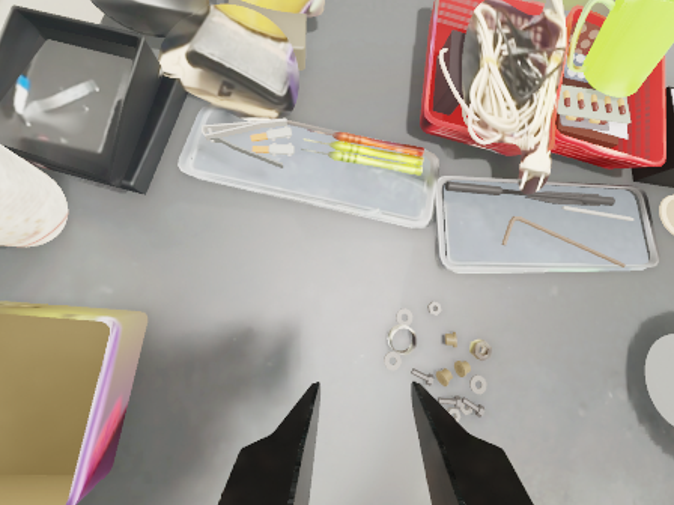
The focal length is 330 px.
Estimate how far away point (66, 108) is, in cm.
29.1
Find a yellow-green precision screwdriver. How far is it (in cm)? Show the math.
Pixel: (369, 152)
Edges: (304, 139), (422, 161)
Apparent span = √((422 − 304)² + (161 − 139)²) = 120 px
Physical span ≈ 12.4 cm
Distance from the camera = focal length × physical span ÷ apparent span = 330 × 12.4 ÷ 120 = 34.1 cm
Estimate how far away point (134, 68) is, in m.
0.27
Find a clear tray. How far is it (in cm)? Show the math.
Pixel: (322, 181)
Edges: (188, 137), (436, 192)
Apparent span = √((436 − 188)² + (192 − 137)²) = 254 px
Physical span ≈ 25.4 cm
Distance from the camera = focal length × physical span ÷ apparent span = 330 × 25.4 ÷ 254 = 33.0 cm
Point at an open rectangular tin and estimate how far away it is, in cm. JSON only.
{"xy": [2, 451], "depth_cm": 24.6}
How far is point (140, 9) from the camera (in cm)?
30.9
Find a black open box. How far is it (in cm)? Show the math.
Pixel: (88, 105)
Edges: (37, 163), (91, 22)
Apparent span = √((91 − 37)² + (163 − 22)²) = 151 px
Physical span ≈ 12.2 cm
Distance from the camera = focal length × physical span ÷ apparent span = 330 × 12.2 ÷ 151 = 26.7 cm
